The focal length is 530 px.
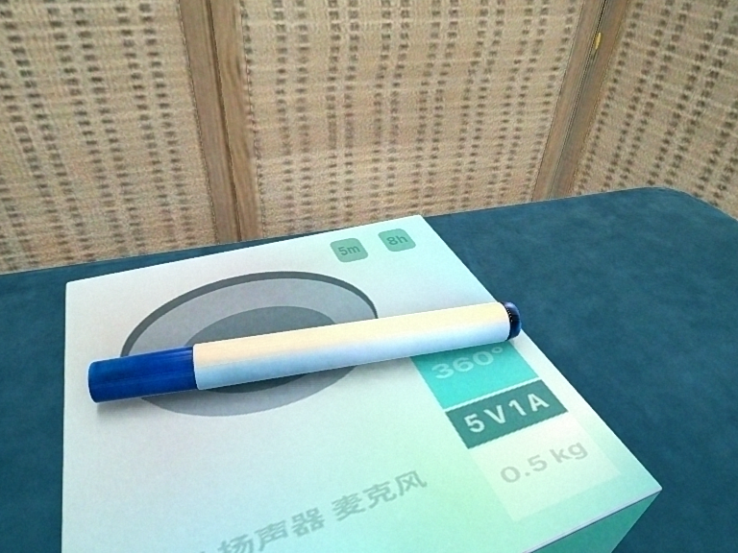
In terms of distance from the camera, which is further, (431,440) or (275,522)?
(431,440)

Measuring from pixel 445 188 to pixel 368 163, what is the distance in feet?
0.447

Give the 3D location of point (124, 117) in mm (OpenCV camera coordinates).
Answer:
(-278, -181, 601)

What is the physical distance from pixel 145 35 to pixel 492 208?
0.406 m

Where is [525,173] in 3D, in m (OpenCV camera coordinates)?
(0.246, -0.162, 0.831)

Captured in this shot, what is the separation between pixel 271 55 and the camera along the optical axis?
612mm

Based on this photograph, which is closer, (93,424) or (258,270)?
(93,424)

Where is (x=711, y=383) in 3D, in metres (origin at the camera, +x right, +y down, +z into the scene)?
(0.213, 0.067, 0.328)

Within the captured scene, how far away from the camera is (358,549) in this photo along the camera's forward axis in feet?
0.449

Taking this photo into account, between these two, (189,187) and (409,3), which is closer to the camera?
(409,3)

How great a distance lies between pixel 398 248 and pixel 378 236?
1.3 centimetres

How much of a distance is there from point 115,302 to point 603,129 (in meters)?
0.730

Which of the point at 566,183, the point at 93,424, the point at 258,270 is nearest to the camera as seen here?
the point at 93,424

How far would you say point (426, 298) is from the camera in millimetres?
217

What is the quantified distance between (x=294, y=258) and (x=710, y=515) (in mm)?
238

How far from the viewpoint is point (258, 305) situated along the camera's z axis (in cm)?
20.8

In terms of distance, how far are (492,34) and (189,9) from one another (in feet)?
1.209

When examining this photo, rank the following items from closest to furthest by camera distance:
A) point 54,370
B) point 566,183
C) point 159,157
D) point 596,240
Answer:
1. point 54,370
2. point 596,240
3. point 159,157
4. point 566,183

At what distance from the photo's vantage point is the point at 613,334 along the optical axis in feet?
1.176

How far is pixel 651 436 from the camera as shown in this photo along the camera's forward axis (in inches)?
11.60

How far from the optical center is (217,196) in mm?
695

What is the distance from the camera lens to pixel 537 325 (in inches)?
14.21

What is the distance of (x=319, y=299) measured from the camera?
21.3 centimetres
